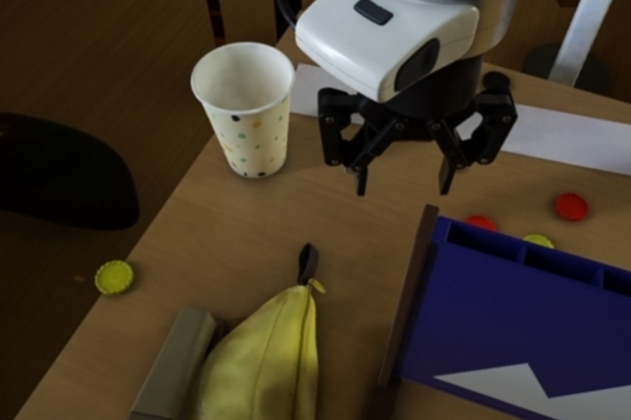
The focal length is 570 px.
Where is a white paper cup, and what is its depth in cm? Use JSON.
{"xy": [240, 117], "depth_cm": 49.0}
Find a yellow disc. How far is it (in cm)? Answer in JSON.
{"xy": [115, 272], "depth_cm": 51.3}
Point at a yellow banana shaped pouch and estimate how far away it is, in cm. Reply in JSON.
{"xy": [255, 419], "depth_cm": 40.1}
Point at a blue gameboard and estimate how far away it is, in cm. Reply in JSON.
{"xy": [567, 363], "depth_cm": 31.6}
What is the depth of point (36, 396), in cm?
45.4
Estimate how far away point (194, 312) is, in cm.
45.5
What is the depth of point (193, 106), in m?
1.635
